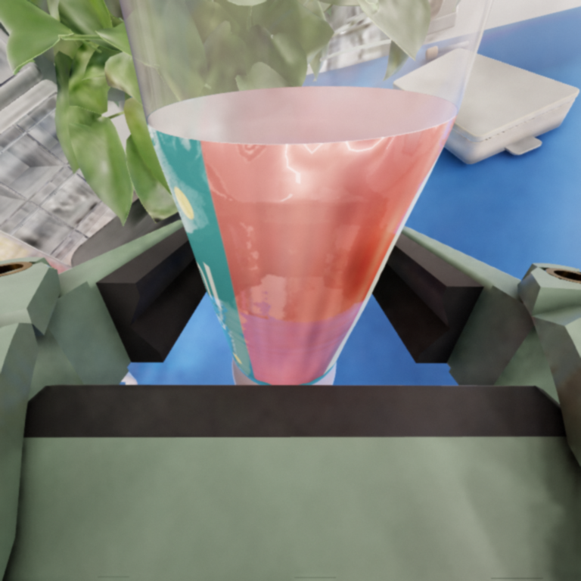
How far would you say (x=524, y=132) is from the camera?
8.82 inches

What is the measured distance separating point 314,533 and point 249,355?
7.3cm

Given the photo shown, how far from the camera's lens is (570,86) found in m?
0.21

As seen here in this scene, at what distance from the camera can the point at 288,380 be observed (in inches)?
3.73

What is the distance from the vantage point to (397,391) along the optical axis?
0.076 feet

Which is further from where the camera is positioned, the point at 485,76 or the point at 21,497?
the point at 485,76

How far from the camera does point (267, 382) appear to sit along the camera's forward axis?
100 mm

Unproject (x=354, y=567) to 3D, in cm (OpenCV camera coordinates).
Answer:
(0.4, 1.6, 1.3)

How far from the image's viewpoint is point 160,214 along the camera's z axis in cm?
23.1

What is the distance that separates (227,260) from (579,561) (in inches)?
2.08

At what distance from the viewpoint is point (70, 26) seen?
18.2 cm

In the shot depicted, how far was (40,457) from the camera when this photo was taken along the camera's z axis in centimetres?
1.8

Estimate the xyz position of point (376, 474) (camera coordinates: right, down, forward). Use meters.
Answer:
(0.006, 0.014, 0.017)

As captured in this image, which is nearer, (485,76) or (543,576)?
(543,576)

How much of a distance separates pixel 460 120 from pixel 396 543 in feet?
1.11

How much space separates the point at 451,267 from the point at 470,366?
22 millimetres

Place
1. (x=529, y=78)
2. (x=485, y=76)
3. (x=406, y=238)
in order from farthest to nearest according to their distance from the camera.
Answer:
(x=485, y=76) > (x=529, y=78) > (x=406, y=238)

